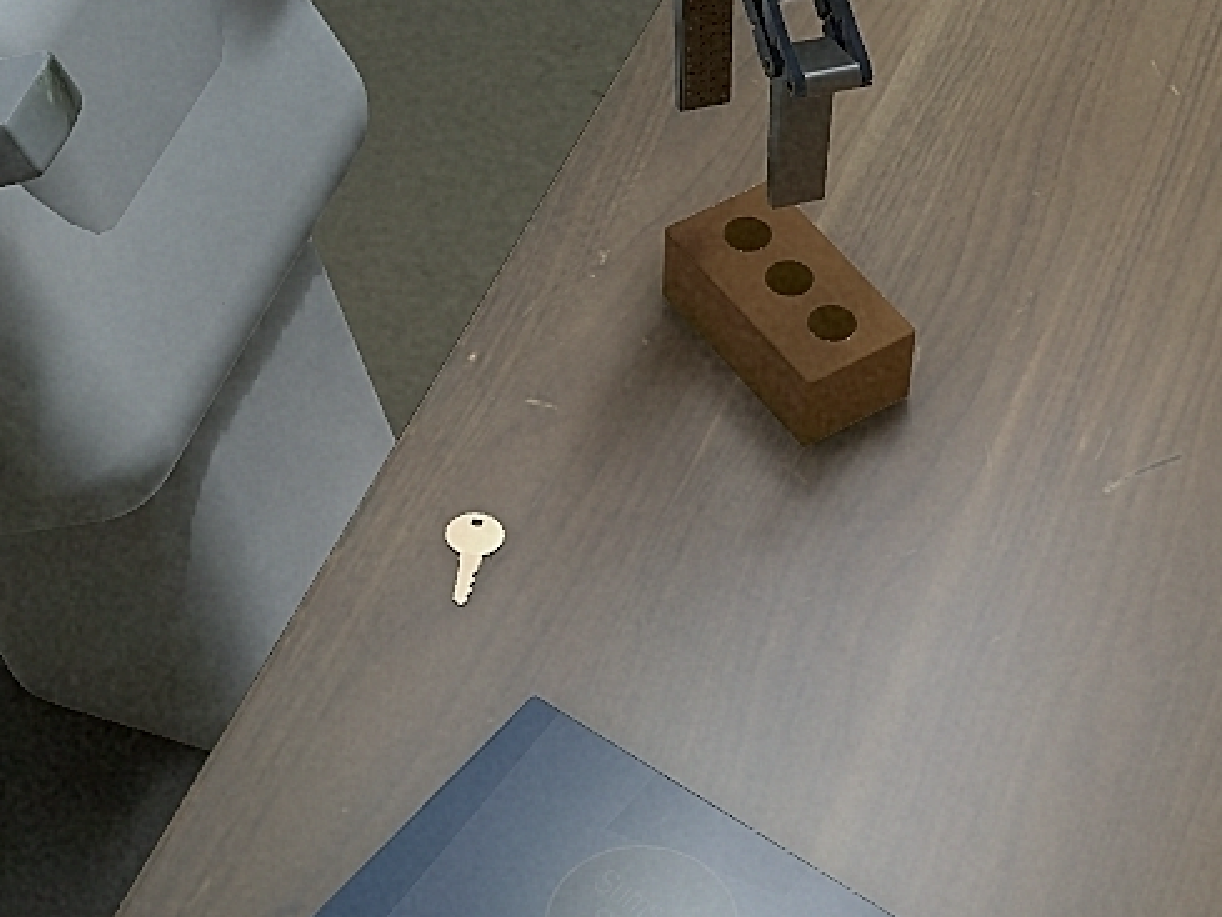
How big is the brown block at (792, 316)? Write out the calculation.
Actual span ≈ 10.8 cm
Opposite edges: (697, 212), (877, 409)
Span in the image = √((877 - 697)² + (409 - 212)²) = 267 px
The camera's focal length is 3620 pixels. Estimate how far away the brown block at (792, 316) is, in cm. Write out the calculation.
Depth = focal length × actual span / span in the image = 3620 × 10.8 / 267 = 146.4 cm
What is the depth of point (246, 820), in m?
1.29
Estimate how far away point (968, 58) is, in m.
1.58
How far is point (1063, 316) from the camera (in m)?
1.49
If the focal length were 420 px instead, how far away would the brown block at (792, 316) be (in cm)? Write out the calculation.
Depth = focal length × actual span / span in the image = 420 × 10.8 / 267 = 17.0 cm
